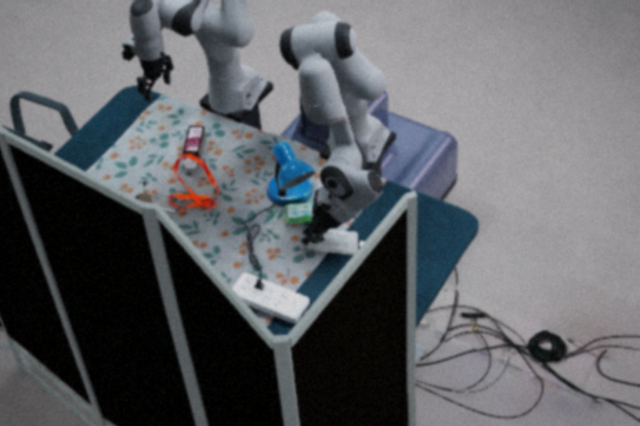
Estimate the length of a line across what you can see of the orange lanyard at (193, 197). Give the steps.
Real span ≈ 14.2 cm
Edges: (168, 197), (212, 197)
Span in pixels = 212 - 168 = 44 px
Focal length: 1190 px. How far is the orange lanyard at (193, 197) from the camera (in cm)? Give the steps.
Distance = focal length * real span / span in pixels = 1190 * 14.2 / 44 = 384.0 cm
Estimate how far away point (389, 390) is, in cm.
315.5
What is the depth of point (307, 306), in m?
3.487
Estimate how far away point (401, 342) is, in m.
3.083
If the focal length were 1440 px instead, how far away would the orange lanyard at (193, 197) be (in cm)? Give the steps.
Distance = focal length * real span / span in pixels = 1440 * 14.2 / 44 = 464.7 cm
